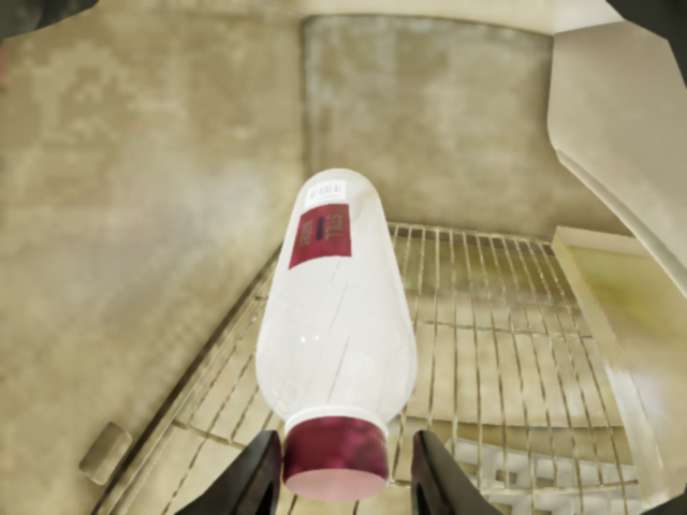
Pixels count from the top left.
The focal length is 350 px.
Query: So how far is the surface at (x=215, y=255) from the bottle at (x=356, y=311) (mm)? Tell me briefly.
Result: Roughly 101 mm.
Query: Tell me how far into the scene the bottle at (x=356, y=311) sits, measured from the camera. Use mm. Tell me briefly.
Result: 106 mm or so.
Query: Tell me the distance from the viewpoint to the surface at (x=103, y=229). Use mm. Tell me briefly.
Result: About 100 mm from the camera.
Query: the camera and the wire rack at (x=446, y=325) more than 76 mm apart? True or false?
Result: true
